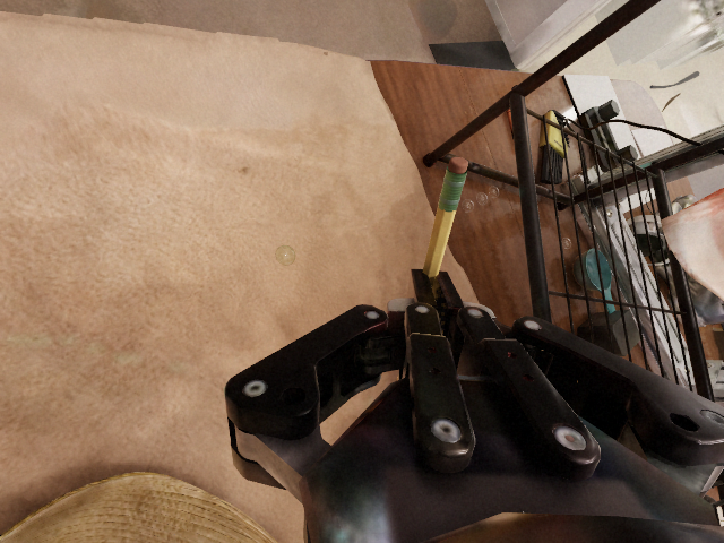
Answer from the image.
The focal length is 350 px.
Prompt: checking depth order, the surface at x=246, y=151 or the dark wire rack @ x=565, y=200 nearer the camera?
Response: the surface at x=246, y=151

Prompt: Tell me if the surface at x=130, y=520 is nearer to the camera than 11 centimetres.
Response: no

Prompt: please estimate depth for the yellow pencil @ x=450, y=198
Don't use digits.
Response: thirteen centimetres

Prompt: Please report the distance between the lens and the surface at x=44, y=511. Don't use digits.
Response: twenty centimetres

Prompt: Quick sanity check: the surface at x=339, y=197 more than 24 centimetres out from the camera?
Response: yes

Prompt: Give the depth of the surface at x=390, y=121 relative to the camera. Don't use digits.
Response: forty-five centimetres

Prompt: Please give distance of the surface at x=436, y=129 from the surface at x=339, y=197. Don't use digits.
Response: twenty centimetres

